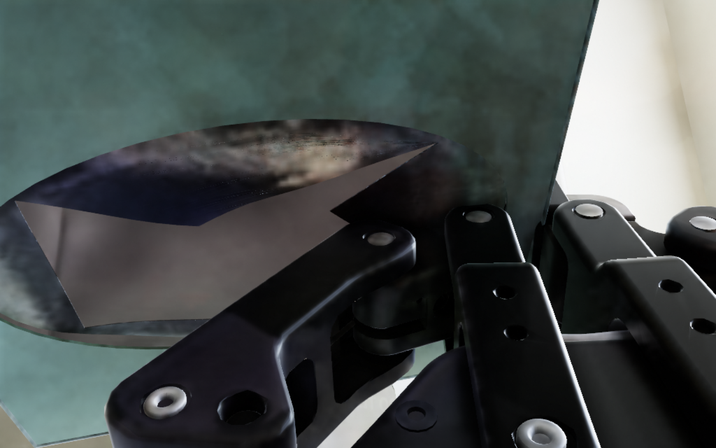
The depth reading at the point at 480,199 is 13.0 centimeters.
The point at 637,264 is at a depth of 10.5 centimeters.
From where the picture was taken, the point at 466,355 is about 9.8 centimeters away.
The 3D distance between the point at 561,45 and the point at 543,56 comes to 0.3 centimeters.
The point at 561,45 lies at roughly 10.7 centimeters from the camera.
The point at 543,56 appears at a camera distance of 10.8 centimeters.
